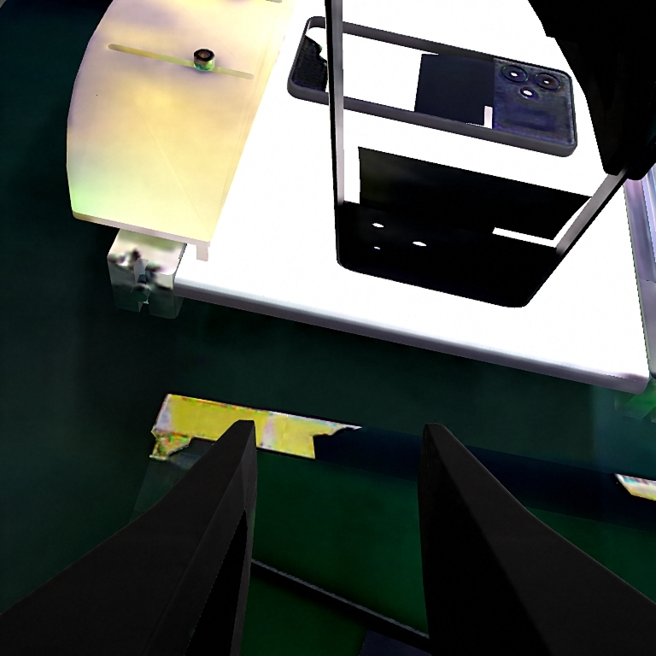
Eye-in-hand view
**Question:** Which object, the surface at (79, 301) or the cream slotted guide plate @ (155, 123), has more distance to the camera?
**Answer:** surface at (79, 301)

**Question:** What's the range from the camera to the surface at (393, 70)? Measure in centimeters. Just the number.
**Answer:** 42.2

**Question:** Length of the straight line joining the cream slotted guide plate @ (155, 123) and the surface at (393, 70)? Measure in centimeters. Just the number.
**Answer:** 15.8

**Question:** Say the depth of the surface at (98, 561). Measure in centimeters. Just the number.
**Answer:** 6.8

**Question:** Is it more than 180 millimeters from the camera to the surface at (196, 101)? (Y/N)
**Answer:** Y

